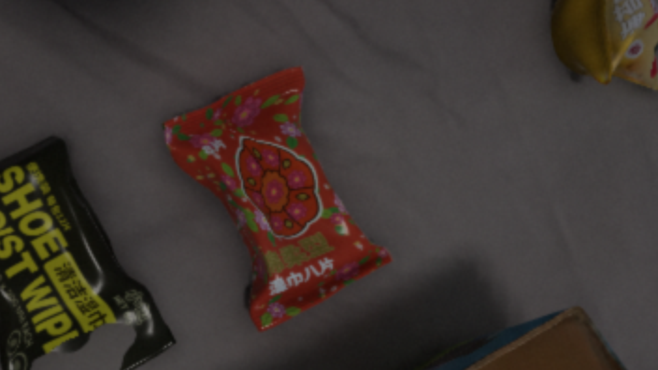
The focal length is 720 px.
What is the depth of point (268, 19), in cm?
41.4
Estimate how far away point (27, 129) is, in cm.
37.4
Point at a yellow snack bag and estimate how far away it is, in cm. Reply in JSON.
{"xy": [621, 43], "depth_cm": 41.9}
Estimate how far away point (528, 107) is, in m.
0.444
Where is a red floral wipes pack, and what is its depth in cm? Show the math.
Location: (313, 262)
Edge pixels: (228, 93), (325, 298)
Size in the image = sqrt((325 - 228)^2 + (298 - 93)^2) = 227 px
True size ≈ 11.8 cm
Depth = focal length * true size / size in the image = 720 * 11.8 / 227 = 37.4 cm
